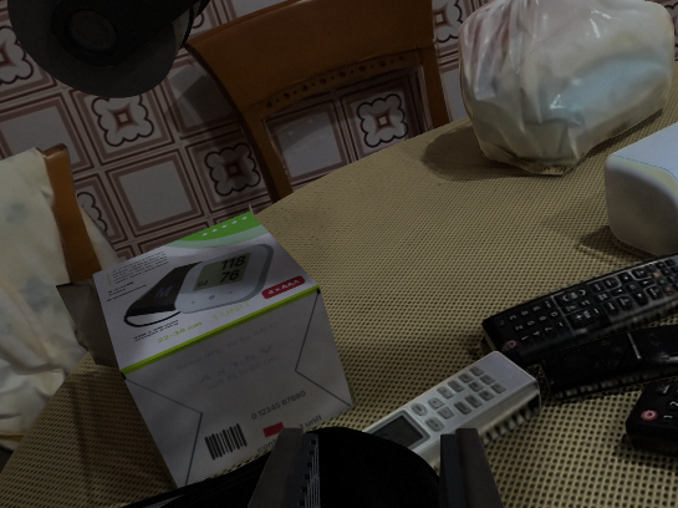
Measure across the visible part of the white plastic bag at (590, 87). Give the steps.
Real span ≈ 21.7 cm
Edge pixels: (460, 87), (670, 87)
Apparent span = 670 - 460 = 210 px
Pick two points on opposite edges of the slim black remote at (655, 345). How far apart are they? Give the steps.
Real span ≈ 3.5 cm
Edge pixels: (651, 327), (662, 379)
Apparent span = sqrt((662 - 651)^2 + (379 - 327)^2) = 53 px
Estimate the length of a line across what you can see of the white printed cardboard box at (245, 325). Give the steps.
Real span ≈ 12.9 cm
Edge pixels: (126, 384), (320, 289)
Apparent span = sqrt((320 - 126)^2 + (384 - 289)^2) = 216 px
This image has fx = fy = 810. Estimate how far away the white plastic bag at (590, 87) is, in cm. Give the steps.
Distance = focal length * real span / apparent span = 810 * 21.7 / 210 = 83.7 cm
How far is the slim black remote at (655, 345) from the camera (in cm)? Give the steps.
Distance = focal length * real span / apparent span = 810 * 3.5 / 53 = 53.5 cm
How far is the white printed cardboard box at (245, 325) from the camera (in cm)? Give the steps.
Distance = focal length * real span / apparent span = 810 * 12.9 / 216 = 48.4 cm
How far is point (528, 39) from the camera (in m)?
0.76
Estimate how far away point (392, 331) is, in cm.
62.2
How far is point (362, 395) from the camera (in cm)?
56.1
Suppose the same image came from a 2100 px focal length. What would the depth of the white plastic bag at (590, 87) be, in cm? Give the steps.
Distance = focal length * real span / apparent span = 2100 * 21.7 / 210 = 217.0 cm
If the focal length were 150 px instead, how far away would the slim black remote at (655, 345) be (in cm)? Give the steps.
Distance = focal length * real span / apparent span = 150 * 3.5 / 53 = 9.9 cm
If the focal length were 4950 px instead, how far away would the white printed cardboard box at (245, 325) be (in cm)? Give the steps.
Distance = focal length * real span / apparent span = 4950 * 12.9 / 216 = 295.6 cm
